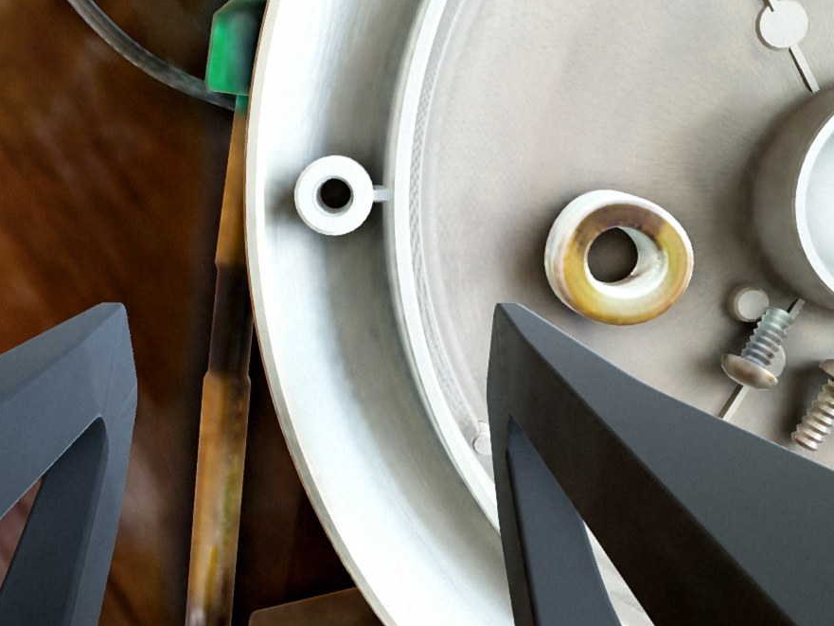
1. How far forward of the tool tip is the small bushing seen at (666, 270), along the tool axis in mm? Answer in JSON.
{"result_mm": 29}
2. Please find the distance between the silver screw seen at (755, 376) and the gripper's fingertips. (Unit: mm) Answer in JSON.
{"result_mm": 76}
3. Is the small bushing seen at (666, 270) on the left or right of the gripper as seen in the photo? Answer in JSON.
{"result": "right"}
4. Along the gripper's pointing direction, would the spot at (528, 17) lie beyond a 100mm advance? Answer in JSON.
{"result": false}
5. How far ahead, along the approach direction, is the spot at (723, 27) from the gripper fingers in mm? Answer in JSON.
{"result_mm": 55}
